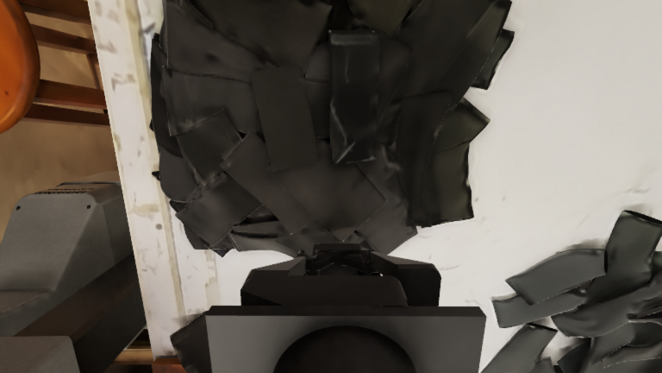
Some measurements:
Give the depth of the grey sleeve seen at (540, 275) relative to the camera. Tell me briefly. The grey sleeve seen at (540, 275) sits about 36.7 cm away.
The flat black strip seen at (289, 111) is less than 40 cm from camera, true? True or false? True.
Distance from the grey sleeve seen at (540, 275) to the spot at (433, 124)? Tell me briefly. Around 23.8 cm.
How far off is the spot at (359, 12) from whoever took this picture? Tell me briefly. 25.2 cm, roughly.
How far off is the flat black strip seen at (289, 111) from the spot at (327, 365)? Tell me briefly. Just about 21.0 cm.
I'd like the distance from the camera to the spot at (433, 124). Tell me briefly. 30.6 cm.
